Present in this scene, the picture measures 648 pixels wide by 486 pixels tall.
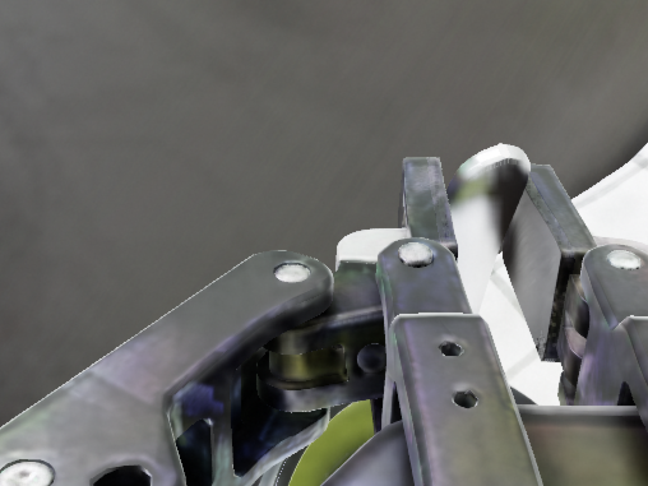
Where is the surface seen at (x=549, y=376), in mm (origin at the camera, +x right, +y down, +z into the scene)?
(86, 51, 331)

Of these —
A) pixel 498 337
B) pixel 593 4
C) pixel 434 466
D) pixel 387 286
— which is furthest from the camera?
pixel 593 4

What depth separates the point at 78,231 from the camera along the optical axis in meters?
0.354

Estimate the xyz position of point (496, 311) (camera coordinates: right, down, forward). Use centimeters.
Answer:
(6.7, 2.7, 33.8)

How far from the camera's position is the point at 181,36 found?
0.381 meters

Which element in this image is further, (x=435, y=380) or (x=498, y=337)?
(x=498, y=337)

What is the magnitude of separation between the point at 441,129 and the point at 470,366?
28.5cm

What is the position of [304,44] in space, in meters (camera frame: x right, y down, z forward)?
(-0.009, -0.087, 0.382)

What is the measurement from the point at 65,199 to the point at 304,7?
0.435 ft

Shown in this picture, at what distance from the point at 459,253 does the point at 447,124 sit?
21.5 centimetres

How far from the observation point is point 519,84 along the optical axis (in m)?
0.381

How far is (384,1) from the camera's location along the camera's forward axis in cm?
39.0

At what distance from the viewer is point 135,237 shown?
35.4cm

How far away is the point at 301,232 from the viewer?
1.172 ft

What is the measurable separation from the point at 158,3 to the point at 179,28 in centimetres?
1.5

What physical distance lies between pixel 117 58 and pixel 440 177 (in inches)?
9.94

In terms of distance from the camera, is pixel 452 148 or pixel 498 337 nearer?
pixel 498 337

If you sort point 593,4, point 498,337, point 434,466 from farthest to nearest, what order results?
point 593,4
point 498,337
point 434,466

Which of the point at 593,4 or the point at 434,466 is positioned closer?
the point at 434,466

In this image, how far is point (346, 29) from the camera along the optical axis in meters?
0.385

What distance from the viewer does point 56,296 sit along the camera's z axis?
346 mm

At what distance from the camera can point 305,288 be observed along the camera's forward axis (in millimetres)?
119

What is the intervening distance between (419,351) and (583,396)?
0.122ft
